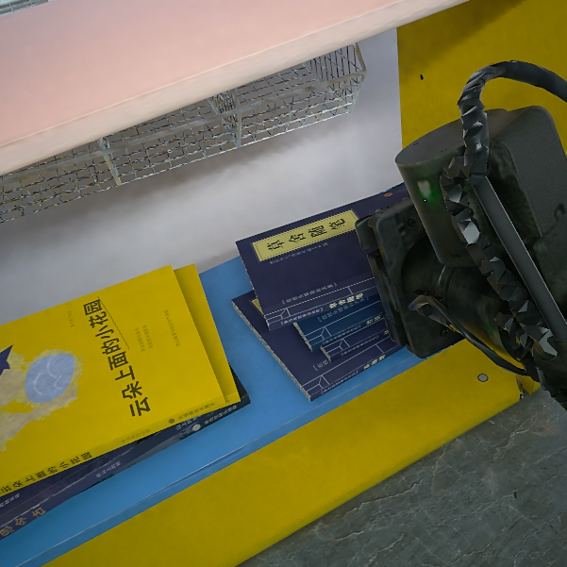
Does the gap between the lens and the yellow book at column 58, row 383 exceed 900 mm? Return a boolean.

false

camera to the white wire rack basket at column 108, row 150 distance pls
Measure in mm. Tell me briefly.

It's 467 mm away.

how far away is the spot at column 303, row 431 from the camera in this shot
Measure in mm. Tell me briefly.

It's 609 mm away.

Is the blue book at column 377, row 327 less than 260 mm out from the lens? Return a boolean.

false

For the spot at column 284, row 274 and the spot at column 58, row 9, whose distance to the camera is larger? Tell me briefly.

The spot at column 284, row 274 is the farther one.

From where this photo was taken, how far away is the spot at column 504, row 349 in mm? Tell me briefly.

318 mm from the camera.

